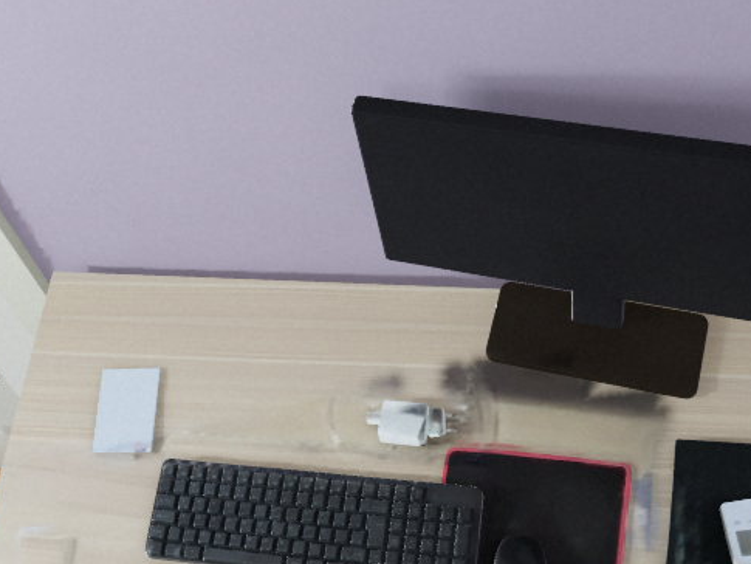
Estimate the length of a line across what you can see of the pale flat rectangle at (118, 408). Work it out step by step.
Real span ≈ 7.7 cm
Edges: (97, 406), (154, 412)
Apparent span = √((154 − 97)² + (412 − 406)²) = 57 px
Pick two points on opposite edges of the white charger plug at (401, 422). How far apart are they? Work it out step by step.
Real span ≈ 9.5 cm
Edges: (367, 419), (445, 427)
Apparent span = √((445 − 367)² + (427 − 419)²) = 78 px
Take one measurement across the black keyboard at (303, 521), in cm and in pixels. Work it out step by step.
Real span ≈ 38.5 cm
Edges: (155, 503), (478, 543)
Apparent span = √((478 − 155)² + (543 − 503)²) = 325 px
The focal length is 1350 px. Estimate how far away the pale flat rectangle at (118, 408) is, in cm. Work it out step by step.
Distance from the camera = focal length × real span ÷ apparent span = 1350 × 7.7 ÷ 57 = 182.4 cm
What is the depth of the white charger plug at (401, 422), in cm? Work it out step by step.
Distance from the camera = focal length × real span ÷ apparent span = 1350 × 9.5 ÷ 78 = 164.4 cm
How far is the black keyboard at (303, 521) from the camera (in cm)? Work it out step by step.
Distance from the camera = focal length × real span ÷ apparent span = 1350 × 38.5 ÷ 325 = 159.9 cm
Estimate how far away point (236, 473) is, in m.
1.62
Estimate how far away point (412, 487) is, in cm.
156.2
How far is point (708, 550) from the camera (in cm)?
146.5
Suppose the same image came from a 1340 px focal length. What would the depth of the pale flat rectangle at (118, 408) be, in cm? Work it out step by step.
Distance from the camera = focal length × real span ÷ apparent span = 1340 × 7.7 ÷ 57 = 181.0 cm
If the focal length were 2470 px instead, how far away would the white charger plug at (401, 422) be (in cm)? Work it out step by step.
Distance from the camera = focal length × real span ÷ apparent span = 2470 × 9.5 ÷ 78 = 300.8 cm
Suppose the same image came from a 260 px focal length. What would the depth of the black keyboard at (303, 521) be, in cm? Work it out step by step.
Distance from the camera = focal length × real span ÷ apparent span = 260 × 38.5 ÷ 325 = 30.8 cm
